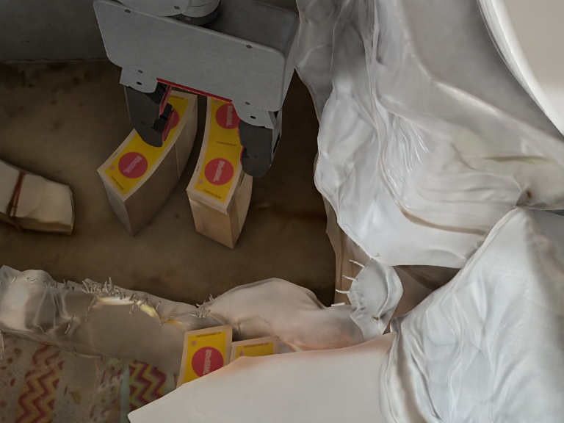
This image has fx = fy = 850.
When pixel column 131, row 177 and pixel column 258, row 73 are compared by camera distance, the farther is pixel column 131, row 177.
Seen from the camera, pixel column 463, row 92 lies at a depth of 639 mm.
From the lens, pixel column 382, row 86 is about 656 mm away.
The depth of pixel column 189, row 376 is 968 mm.
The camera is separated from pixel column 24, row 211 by 1100 mm.
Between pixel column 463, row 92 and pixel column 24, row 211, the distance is 666 mm.
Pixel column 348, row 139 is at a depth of 857 mm.
